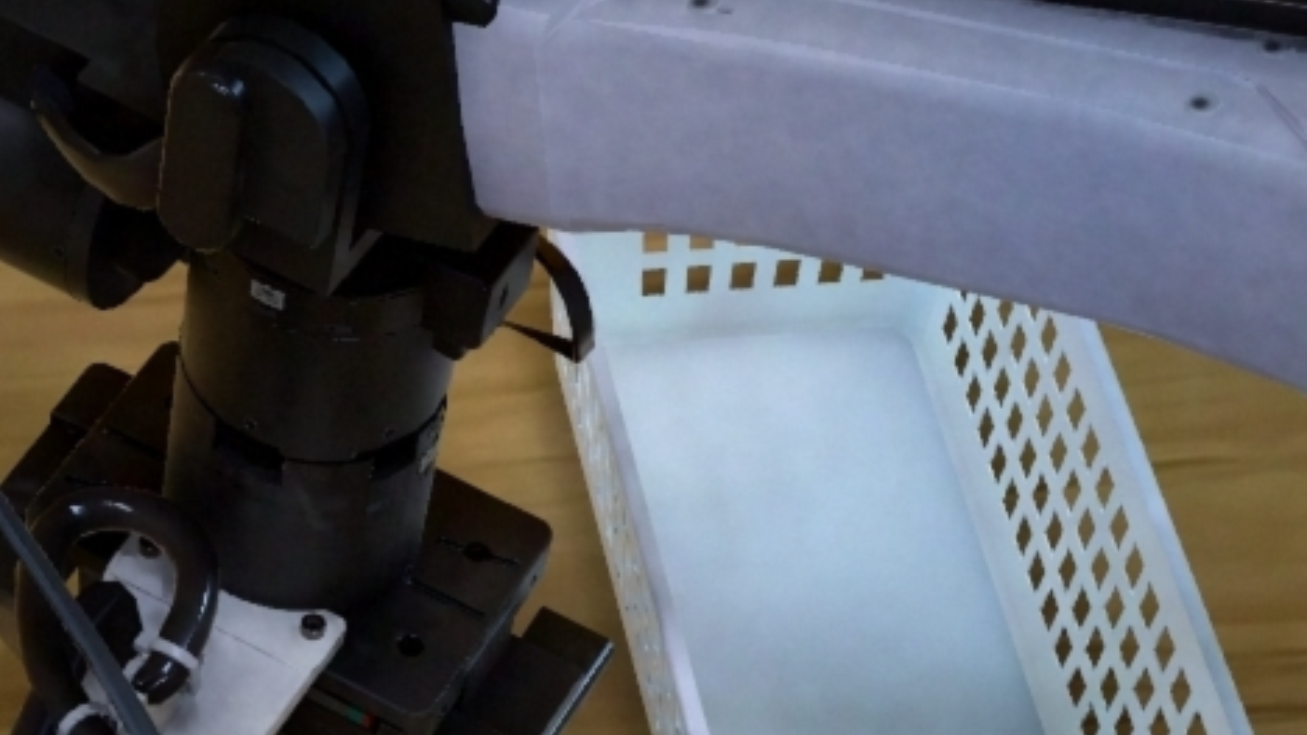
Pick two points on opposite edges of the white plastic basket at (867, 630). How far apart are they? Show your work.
Physical size ≈ 13.2 cm
Opposite edges: (639, 691), (1181, 550)
Size in the image = √((1181 − 639)² + (691 − 550)²) = 560 px
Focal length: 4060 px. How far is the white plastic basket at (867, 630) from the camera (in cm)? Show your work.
Depth = focal length × physical size ÷ size in the image = 4060 × 13.2 ÷ 560 = 95.7 cm
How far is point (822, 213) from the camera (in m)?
0.717
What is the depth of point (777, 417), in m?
1.076
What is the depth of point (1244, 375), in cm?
110.1
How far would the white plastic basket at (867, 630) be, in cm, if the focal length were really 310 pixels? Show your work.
Depth = focal length × physical size ÷ size in the image = 310 × 13.2 ÷ 560 = 7.3 cm
